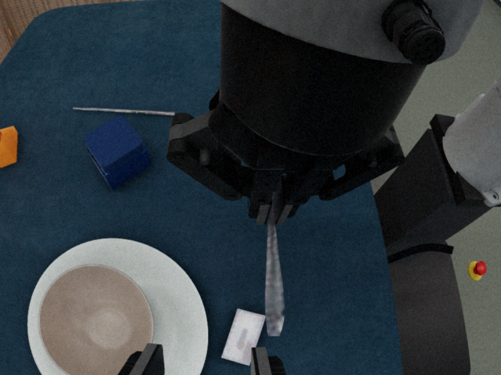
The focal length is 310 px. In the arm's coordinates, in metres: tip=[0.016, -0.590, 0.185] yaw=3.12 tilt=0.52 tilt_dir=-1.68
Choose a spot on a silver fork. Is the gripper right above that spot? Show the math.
Silver fork: at (273, 260)
Going straight down, the gripper lands at: (212, 353)
Error right in the picture ≈ 0.044 m
Error up in the picture ≈ 0.069 m
Picture right, in the arm's axes = (cos(yaw), sin(yaw)) = (cos(3.12), sin(3.12)) = (-1.000, 0.022)
Picture up, in the arm's axes = (-sin(yaw), cos(yaw)) = (-0.022, -1.000)
Move = error right × picture right + error up × picture up = 0.044 × (-1.000, 0.022) + 0.069 × (-0.022, -1.000) = (-0.046, -0.068) m
Goal = tip + move = (0.016, -0.590) + (-0.046, -0.068) = (-0.030, -0.658) m
Length of the move = √((-0.046)² + (-0.068)²) = 0.082 m
Lined up (within 0.02 m)? 0.082 ≥ 0.02, so no
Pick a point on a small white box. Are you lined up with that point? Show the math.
Small white box: at (249, 332)
Going straight down, the gripper lands at: (212, 353)
Error right in the picture ≈ 0.038 m
Error up in the picture ≈ 0.024 m
Picture right, in the arm's axes = (cos(yaw), sin(yaw)) = (cos(3.12), sin(3.12)) = (-1.000, 0.022)
Picture up, in the arm's axes = (-sin(yaw), cos(yaw)) = (-0.022, -1.000)
Move = error right × picture right + error up × picture up = 0.038 × (-1.000, 0.022) + 0.024 × (-0.022, -1.000) = (-0.039, -0.023) m
Goal = tip + move = (0.016, -0.590) + (-0.039, -0.023) = (-0.023, -0.613) m
Length of the move = √((-0.039)² + (-0.023)²) = 0.045 m
Lined up (within 0.02 m)? 0.045 ≥ 0.02, so no
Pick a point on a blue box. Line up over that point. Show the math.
Blue box: at (117, 154)
Going straight down, the gripper lands at: (212, 353)
Error right in the picture ≈ -0.120 m
Error up in the picture ≈ 0.215 m
Picture right, in the arm's axes = (cos(yaw), sin(yaw)) = (cos(3.12), sin(3.12)) = (-1.000, 0.022)
Picture up, in the arm's axes = (-sin(yaw), cos(yaw)) = (-0.022, -1.000)
Move = error right × picture right + error up × picture up = -0.120 × (-1.000, 0.022) + 0.215 × (-0.022, -1.000) = (0.115, -0.218) m
Goal = tip + move = (0.016, -0.590) + (0.115, -0.218) = (0.131, -0.808) m
Length of the move = √(0.115² + (-0.218)²) = 0.246 m
Lined up before the move (within 0.02 m)? 0.246 ≥ 0.02, so no
